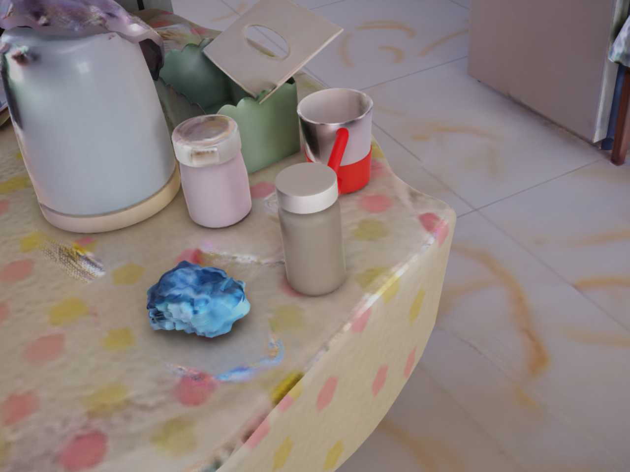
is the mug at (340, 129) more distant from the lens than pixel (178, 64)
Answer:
nope
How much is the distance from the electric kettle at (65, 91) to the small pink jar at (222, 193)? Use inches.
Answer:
6.5 inches
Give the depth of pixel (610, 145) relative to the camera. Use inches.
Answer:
84.8 inches
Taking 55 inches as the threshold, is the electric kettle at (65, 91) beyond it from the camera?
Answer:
nope
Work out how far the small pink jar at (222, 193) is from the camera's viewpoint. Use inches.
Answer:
27.5 inches
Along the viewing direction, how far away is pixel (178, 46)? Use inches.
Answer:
41.4 inches
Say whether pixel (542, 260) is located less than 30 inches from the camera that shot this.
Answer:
nope
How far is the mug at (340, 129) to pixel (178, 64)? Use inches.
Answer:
10.7 inches
